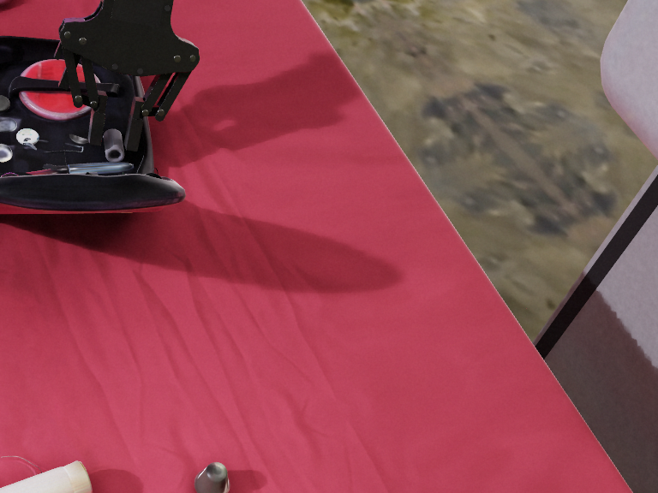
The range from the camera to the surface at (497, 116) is 7 ft.
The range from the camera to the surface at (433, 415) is 2 ft.
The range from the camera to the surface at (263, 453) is 2 ft.
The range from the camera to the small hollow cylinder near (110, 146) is 2 ft.
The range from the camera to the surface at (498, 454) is 2 ft.
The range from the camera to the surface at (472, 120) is 7 ft.
